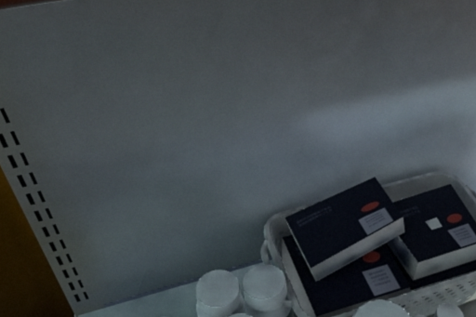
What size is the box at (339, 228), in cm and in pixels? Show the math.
True size ≈ 10.8 cm
Edges: (300, 250), (392, 201)
Apparent size = √((392 − 300)² + (250 − 201)²) = 104 px
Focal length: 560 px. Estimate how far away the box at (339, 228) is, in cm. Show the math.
Depth = focal length × true size ÷ apparent size = 560 × 10.8 ÷ 104 = 58.2 cm
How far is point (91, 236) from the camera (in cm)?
55.8
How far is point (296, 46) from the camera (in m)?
0.48
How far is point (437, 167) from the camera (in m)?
0.68
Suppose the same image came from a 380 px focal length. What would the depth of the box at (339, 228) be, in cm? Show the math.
Depth = focal length × true size ÷ apparent size = 380 × 10.8 ÷ 104 = 39.5 cm
